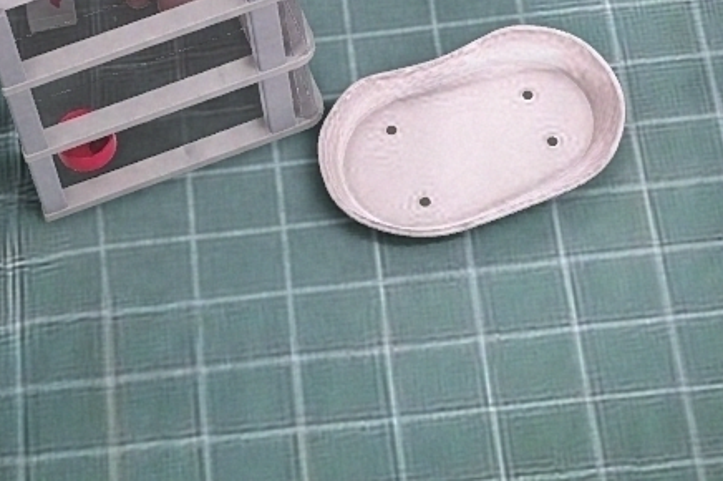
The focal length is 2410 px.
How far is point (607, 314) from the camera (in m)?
1.22
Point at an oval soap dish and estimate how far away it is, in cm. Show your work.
Pixel: (551, 136)
Opposite edges: (325, 186), (618, 80)
Apparent span = √((618 − 325)² + (186 − 80)²) = 312 px
True span ≈ 16.5 cm
Distance from the camera = focal length × true span / apparent span = 2410 × 16.5 / 312 = 127.5 cm
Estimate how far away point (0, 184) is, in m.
1.29
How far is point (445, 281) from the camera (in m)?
1.24
